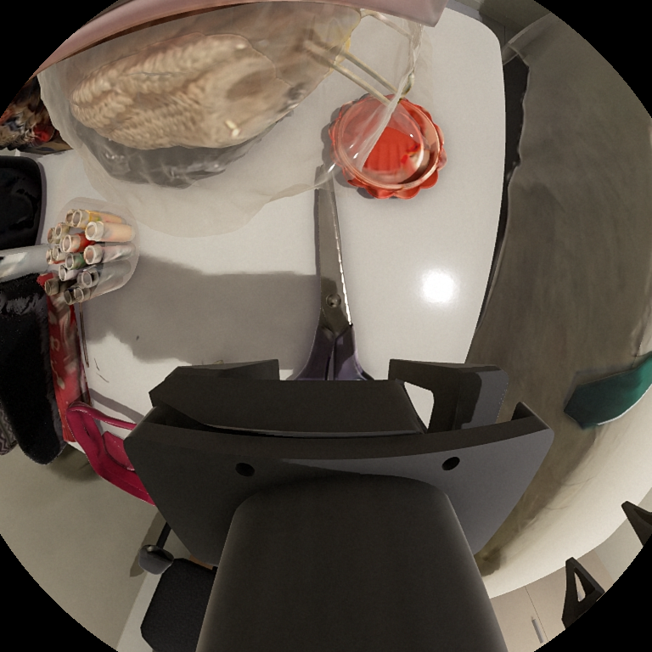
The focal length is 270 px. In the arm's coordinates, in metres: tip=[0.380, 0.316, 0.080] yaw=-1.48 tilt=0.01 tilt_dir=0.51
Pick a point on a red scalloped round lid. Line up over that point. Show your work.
Red scalloped round lid: pixel (385, 173)
Spot straight below the gripper: (332, 346)
Offset right in the picture: about 0.034 m
Offset up in the picture: about 0.121 m
Picture right, in the arm's axes = (cos(yaw), sin(yaw)) = (cos(-1.48), sin(-1.48)) = (0.091, -0.996)
Picture up, in the arm's axes = (-sin(yaw), cos(yaw)) = (0.996, 0.091)
Move = offset right * picture right + offset up * picture up = 0.034 * (0.091, -0.996) + 0.121 * (0.996, 0.091) = (0.124, -0.023) m
Target = tip + move = (0.380, 0.316) + (0.124, -0.023) = (0.504, 0.293) m
Length of the move = sqrt(0.124^2 + (-0.023)^2) = 0.126 m
Lined up to begin with (within 0.02 m)? 0.126 >= 0.02, so no
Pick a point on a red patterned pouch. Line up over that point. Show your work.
Red patterned pouch: pixel (69, 392)
Spot straight below the gripper: (332, 346)
Offset right in the picture: about -0.277 m
Offset up in the picture: about -0.054 m
Picture right, in the arm's axes = (cos(yaw), sin(yaw)) = (cos(-1.48), sin(-1.48)) = (0.091, -0.996)
Picture up, in the arm's axes = (-sin(yaw), cos(yaw)) = (0.996, 0.091)
Move = offset right * picture right + offset up * picture up = -0.277 * (0.091, -0.996) + (-0.054) * (0.996, 0.091) = (-0.079, 0.271) m
Target = tip + move = (0.380, 0.316) + (-0.079, 0.271) = (0.301, 0.587) m
Length of the move = sqrt((-0.079)^2 + 0.271^2) = 0.282 m
Lined up to begin with (within 0.02 m)? 0.282 >= 0.02, so no
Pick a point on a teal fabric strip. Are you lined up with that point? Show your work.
Teal fabric strip: pixel (601, 398)
Spot straight below the gripper: (332, 346)
Offset right in the picture: about 0.406 m
Offset up in the picture: about -0.102 m
Picture right, in the arm's axes = (cos(yaw), sin(yaw)) = (cos(-1.48), sin(-1.48)) = (0.091, -0.996)
Picture up, in the arm's axes = (-sin(yaw), cos(yaw)) = (0.996, 0.091)
Move = offset right * picture right + offset up * picture up = 0.406 * (0.091, -0.996) + (-0.102) * (0.996, 0.091) = (-0.065, -0.414) m
Target = tip + move = (0.380, 0.316) + (-0.065, -0.414) = (0.315, -0.098) m
Length of the move = sqrt((-0.065)^2 + (-0.414)^2) = 0.419 m
Lined up (within 0.02 m)? 0.419 >= 0.02, so no
